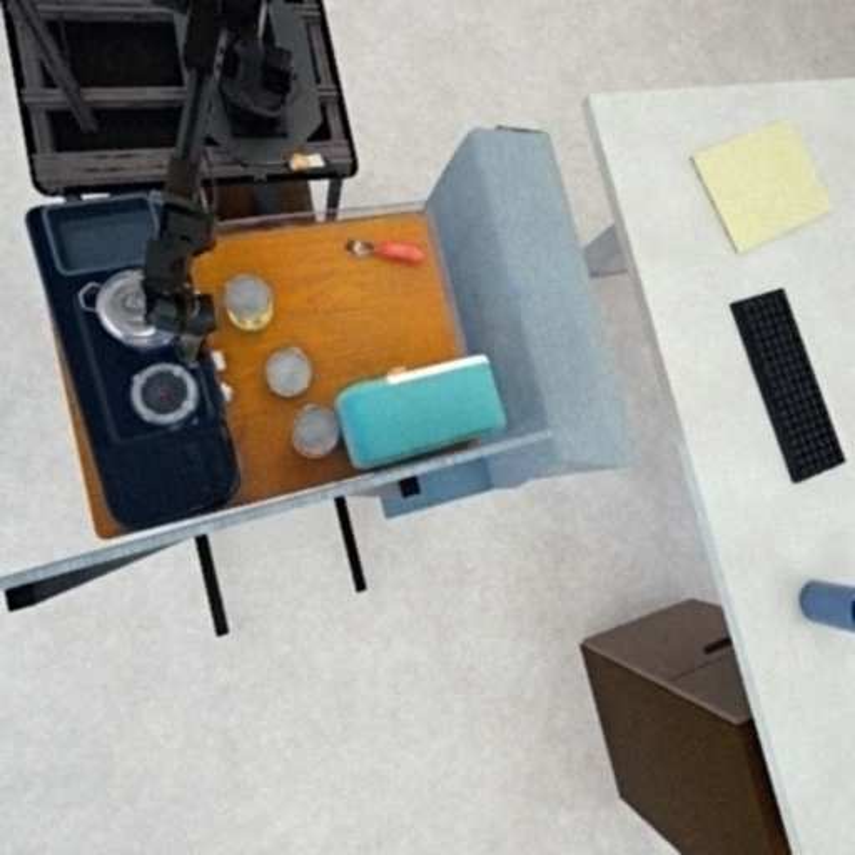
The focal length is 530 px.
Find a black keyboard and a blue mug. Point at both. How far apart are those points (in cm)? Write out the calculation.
Black keyboard: pixel (784, 364), depth: about 101.1 cm
Blue mug: pixel (812, 600), depth: about 93.9 cm
Offset in the image plane: about 42.7 cm
Depth offset = 101.1 - 93.9 = 7.2 cm
Straight-line distance = sqrt(offset in the image plane^2 + depth offset^2) = sqrt(42.7^2 + 7.2^2) = 43.3 cm
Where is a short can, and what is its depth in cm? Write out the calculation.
Location: (296, 373)
Edges: (281, 350), (296, 395)
Apparent span = sqrt((296 - 281)^2 + (395 - 350)^2) = 47 px
True span: about 7.0 cm
Distance from the camera = focal length * true span / apparent span = 530 * 7.0 / 47 = 78.9 cm
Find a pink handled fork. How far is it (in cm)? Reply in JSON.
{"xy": [364, 251], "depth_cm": 87.0}
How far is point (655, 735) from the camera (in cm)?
132.6
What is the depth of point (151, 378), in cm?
73.1
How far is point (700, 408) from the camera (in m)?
0.97
